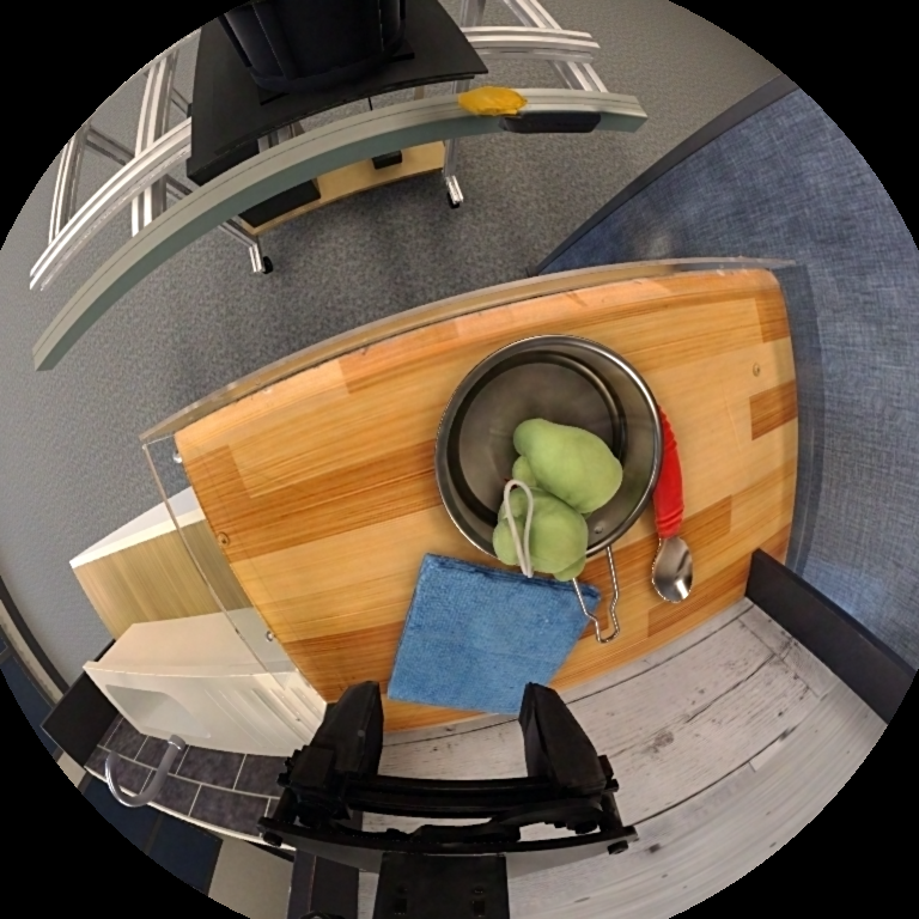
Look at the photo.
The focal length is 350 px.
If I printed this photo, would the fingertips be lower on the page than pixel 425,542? Yes.
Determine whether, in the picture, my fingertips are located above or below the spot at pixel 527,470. Below.
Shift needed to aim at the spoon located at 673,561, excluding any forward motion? Right 0.138 m, up 0.016 m.
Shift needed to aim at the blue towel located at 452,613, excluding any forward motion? Right 0.000 m, up 0.002 m.
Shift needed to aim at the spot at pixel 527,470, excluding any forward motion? Right 0.030 m, up 0.082 m.
